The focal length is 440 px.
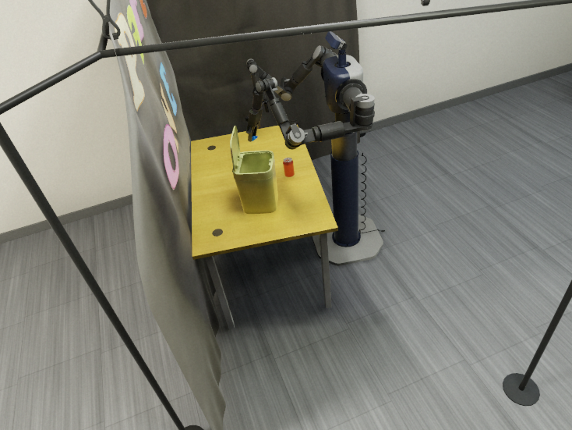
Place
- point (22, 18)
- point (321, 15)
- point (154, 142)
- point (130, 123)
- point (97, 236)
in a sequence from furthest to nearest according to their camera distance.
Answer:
point (97, 236) > point (321, 15) > point (22, 18) > point (154, 142) > point (130, 123)

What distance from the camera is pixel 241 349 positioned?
2694 millimetres

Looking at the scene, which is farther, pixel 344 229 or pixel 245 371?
pixel 344 229

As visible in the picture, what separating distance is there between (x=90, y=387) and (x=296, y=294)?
1.378 metres

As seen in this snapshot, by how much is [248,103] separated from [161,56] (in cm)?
92.0

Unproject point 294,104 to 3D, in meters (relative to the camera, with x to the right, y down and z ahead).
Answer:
(0.069, -0.933, 3.698)

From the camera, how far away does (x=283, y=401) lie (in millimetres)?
2420

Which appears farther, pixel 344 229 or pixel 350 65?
pixel 344 229

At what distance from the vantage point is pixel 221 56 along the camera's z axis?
127.04 inches

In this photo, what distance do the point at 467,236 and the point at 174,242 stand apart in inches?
86.77

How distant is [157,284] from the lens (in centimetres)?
155.7

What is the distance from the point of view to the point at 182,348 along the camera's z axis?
1.753m

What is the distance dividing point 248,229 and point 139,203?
100.4 cm

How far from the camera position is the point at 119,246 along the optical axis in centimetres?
352.1

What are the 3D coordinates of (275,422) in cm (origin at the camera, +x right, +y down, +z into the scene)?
(-5.6, 110.9, 233.8)

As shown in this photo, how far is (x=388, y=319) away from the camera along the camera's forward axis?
8.987 ft

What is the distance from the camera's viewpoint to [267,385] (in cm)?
249.8
